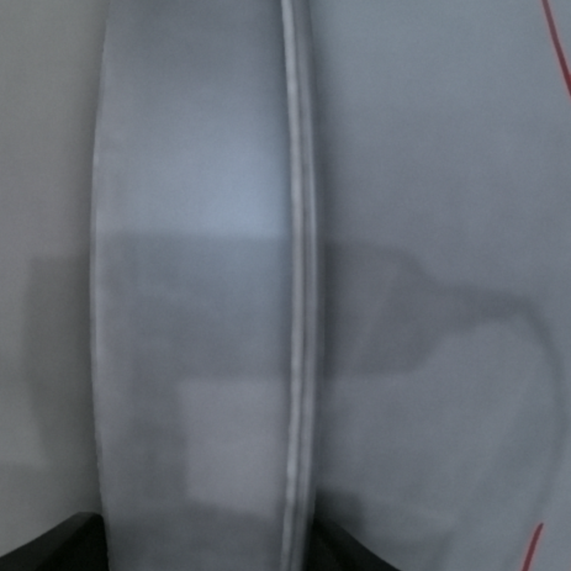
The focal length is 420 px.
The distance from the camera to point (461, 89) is 10 cm.
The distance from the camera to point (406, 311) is 10 cm.
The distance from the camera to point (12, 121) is 9 cm.
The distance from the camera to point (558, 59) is 11 cm.
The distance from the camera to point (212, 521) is 9 cm.
